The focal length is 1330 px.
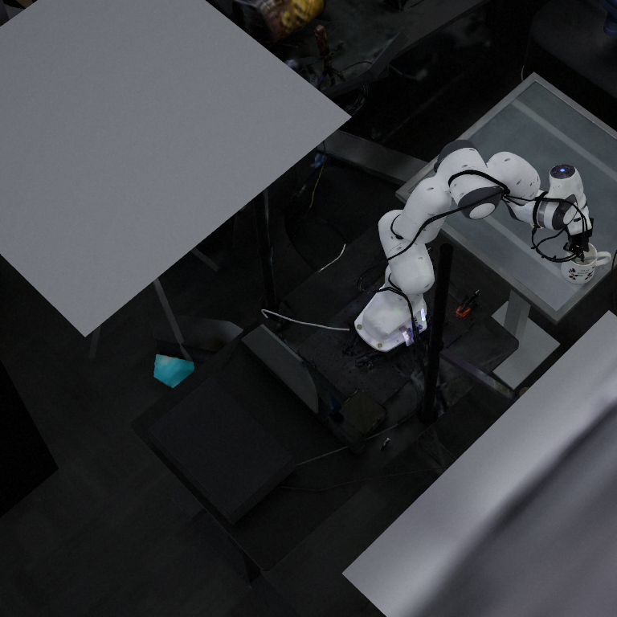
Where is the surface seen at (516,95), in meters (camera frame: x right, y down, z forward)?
(0.678, -0.696, 4.333)

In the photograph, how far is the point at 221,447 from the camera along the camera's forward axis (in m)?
3.699

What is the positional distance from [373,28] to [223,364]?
6.038ft

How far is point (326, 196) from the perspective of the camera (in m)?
4.857

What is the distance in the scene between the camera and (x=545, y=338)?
510.1 centimetres

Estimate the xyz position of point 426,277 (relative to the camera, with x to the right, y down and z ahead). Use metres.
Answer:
(0.317, -0.083, 3.554)

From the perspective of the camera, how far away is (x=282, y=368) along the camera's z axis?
3697 mm

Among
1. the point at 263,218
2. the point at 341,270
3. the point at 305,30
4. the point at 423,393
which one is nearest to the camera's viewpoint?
the point at 263,218

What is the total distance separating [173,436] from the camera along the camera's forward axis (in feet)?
12.199

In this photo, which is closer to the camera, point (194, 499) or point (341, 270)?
point (194, 499)

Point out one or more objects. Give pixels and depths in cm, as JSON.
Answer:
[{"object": "thin upright panel", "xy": [277, 354], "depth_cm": 364.5}]

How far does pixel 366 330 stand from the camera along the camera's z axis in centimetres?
388.1

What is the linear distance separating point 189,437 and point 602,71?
8.185 feet

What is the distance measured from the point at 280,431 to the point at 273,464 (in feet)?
0.539

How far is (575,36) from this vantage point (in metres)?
5.323

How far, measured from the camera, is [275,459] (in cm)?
367.7

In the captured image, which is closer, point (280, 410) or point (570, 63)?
point (280, 410)

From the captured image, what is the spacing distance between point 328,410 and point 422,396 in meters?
0.315
